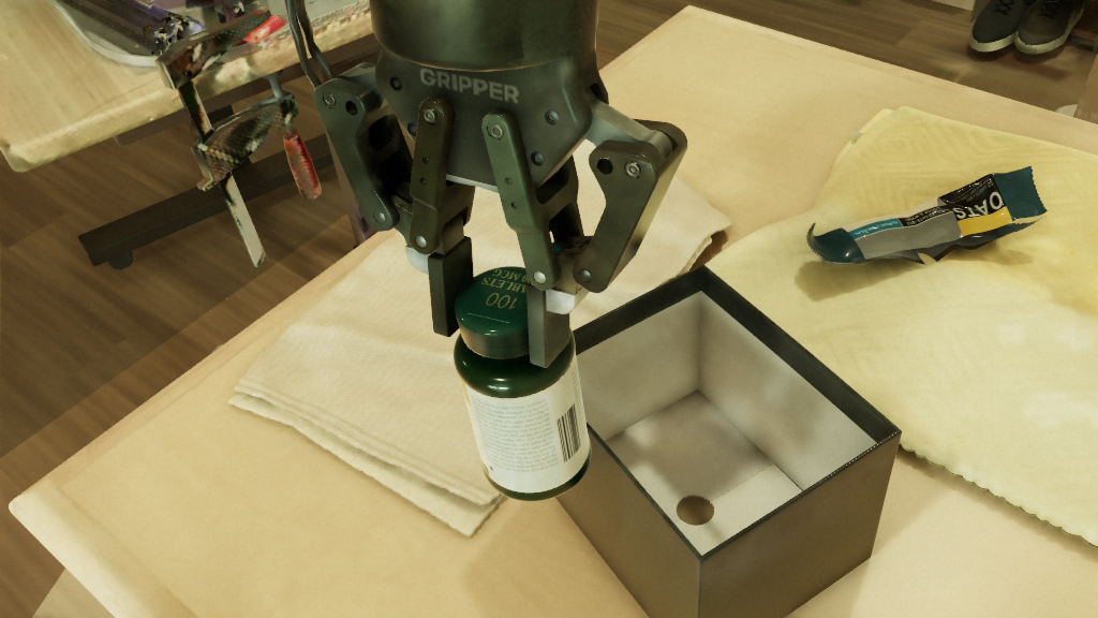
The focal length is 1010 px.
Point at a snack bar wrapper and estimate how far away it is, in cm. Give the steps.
Position in the image: (953, 217)
Edge pixels: (820, 257), (1038, 196)
Size in the image = √((1038 − 820)² + (257 − 196)²) = 226 px
Physical size ≈ 15.5 cm
Depth = focal length × physical size ÷ size in the image = 1010 × 15.5 ÷ 226 = 69.3 cm
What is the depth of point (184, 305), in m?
1.920
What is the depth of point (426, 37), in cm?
30.0
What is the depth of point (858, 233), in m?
0.688
